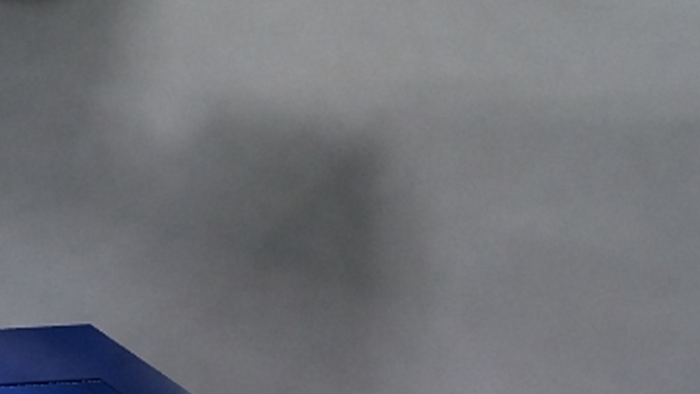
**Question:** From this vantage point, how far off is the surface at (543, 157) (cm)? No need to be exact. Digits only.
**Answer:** 38

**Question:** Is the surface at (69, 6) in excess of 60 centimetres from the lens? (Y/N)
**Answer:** N

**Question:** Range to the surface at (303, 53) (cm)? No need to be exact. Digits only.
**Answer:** 39

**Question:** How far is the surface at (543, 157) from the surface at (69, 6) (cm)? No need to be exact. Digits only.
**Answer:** 9

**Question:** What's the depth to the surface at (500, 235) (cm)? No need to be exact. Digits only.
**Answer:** 36

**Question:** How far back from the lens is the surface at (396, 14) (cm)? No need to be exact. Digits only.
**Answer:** 40

